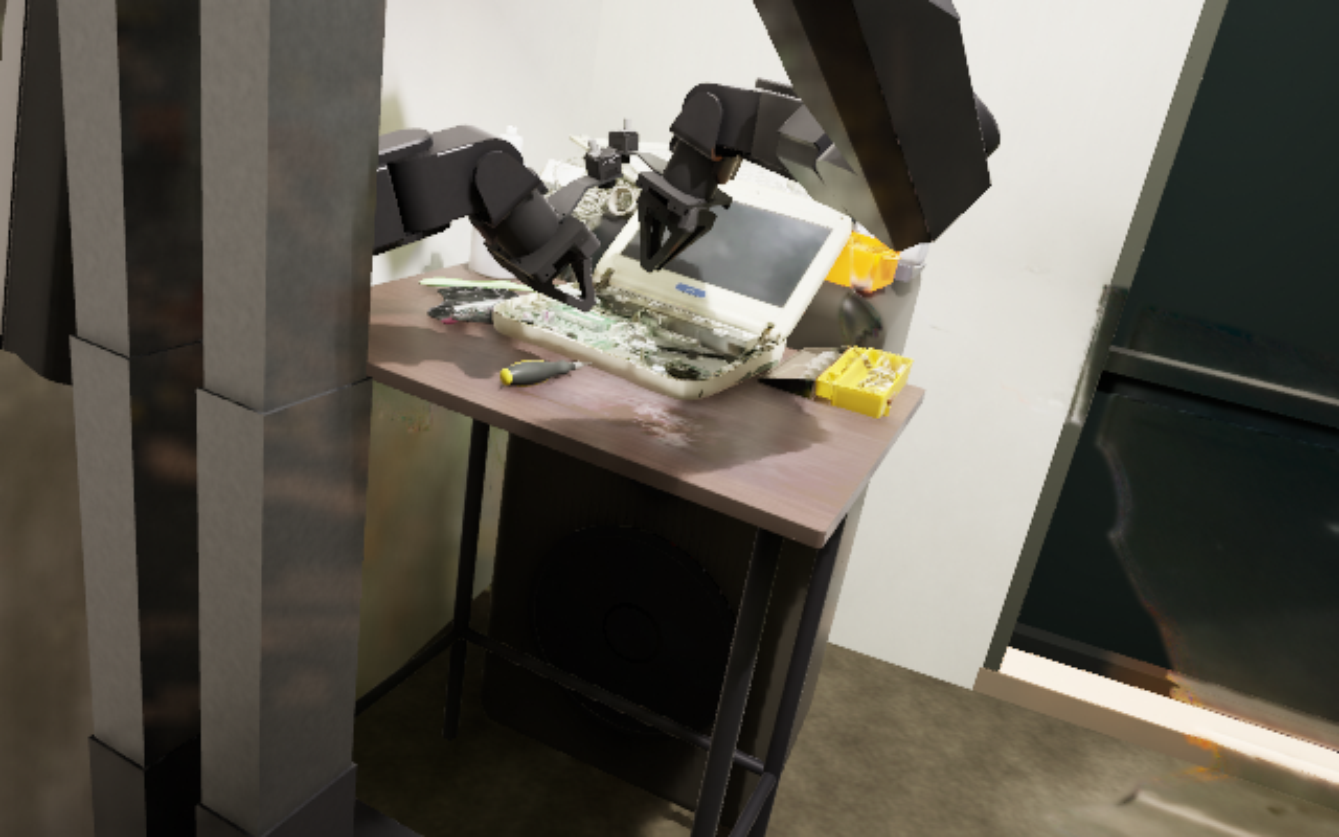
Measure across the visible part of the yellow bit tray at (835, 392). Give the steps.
Actual size ≈ 8.4 cm
Edge pixels: (828, 369), (901, 390)
Apparent size = √((901 − 828)² + (390 − 369)²) = 76 px
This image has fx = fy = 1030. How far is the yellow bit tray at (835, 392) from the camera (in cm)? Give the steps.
Depth = focal length × actual size ÷ apparent size = 1030 × 8.4 ÷ 76 = 113.8 cm
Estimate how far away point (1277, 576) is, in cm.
169.3
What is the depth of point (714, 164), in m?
1.026
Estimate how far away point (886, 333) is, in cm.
122.3
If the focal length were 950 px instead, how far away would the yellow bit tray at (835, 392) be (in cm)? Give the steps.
Depth = focal length × actual size ÷ apparent size = 950 × 8.4 ÷ 76 = 105.0 cm
